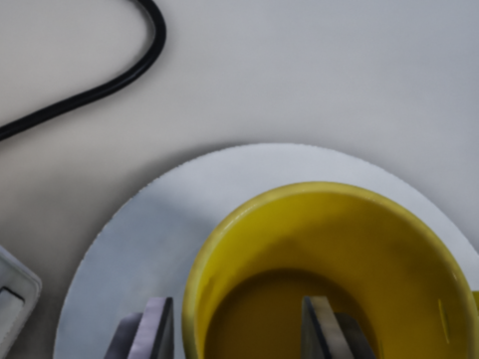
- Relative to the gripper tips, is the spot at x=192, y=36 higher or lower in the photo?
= higher
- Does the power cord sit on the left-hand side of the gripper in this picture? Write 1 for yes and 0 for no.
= 1
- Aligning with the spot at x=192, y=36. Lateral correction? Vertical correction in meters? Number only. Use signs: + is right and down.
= [-0.022, -0.089]
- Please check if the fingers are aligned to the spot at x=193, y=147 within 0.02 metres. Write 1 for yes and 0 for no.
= 0
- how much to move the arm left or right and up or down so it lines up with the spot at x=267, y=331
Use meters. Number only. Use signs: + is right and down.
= [+0.015, +0.038]
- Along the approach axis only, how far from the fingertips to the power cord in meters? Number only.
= 0.153
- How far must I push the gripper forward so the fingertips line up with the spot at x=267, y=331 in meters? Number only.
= 0.069
